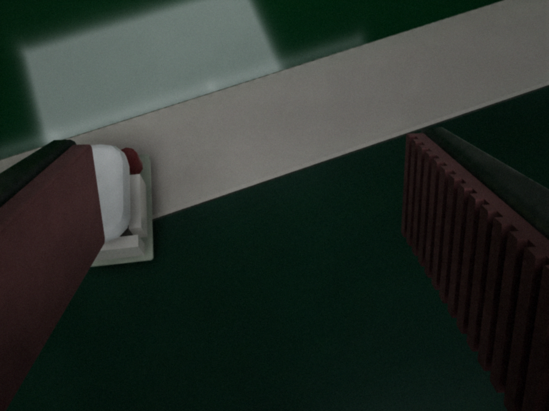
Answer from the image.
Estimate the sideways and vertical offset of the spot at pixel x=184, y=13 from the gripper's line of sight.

Left: 1.1 inches and up: 1.0 inches.

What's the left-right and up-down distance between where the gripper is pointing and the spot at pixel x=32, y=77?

Left: 3.3 inches and up: 0.1 inches.

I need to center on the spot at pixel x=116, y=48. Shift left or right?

Left.

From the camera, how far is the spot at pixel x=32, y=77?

8.6 inches.

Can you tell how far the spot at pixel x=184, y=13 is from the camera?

9.0 inches.

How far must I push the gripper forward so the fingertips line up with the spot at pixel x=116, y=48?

5.0 inches.

